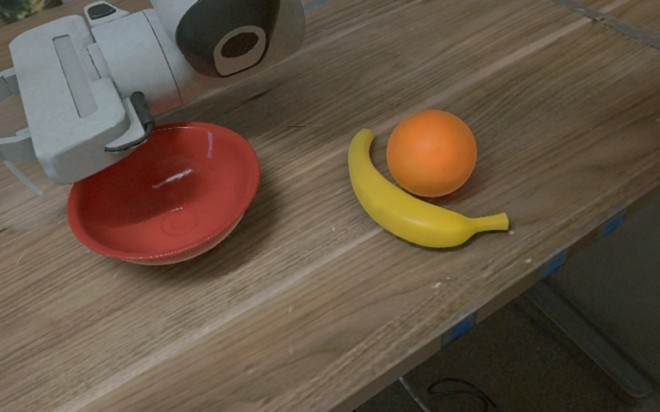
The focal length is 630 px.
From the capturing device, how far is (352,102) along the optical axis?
0.676 m

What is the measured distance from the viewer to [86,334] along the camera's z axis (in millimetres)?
503

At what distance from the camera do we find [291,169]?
613 millimetres

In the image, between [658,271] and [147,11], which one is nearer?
[147,11]

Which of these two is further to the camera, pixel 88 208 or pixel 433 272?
pixel 88 208

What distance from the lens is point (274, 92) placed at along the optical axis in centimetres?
70.3

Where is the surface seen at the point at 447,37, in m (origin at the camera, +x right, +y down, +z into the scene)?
(0.138, -0.199, 0.744)

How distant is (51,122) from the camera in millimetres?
495

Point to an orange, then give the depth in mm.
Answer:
(424, 152), 519 mm

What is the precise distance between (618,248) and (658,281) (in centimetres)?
9.4

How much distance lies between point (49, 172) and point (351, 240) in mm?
247

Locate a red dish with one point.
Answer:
(113,210)

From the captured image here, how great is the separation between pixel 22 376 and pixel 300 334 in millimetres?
214

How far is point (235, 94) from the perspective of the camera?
0.707m

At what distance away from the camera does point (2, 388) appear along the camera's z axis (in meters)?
0.476

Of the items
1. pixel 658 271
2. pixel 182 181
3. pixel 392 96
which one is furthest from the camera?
pixel 658 271

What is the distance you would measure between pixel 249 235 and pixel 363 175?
11.3cm

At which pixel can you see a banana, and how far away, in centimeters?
(446,231), 50.6 centimeters

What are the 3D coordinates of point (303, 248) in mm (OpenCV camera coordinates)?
(-22, 36, 542)

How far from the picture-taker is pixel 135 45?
52.5cm
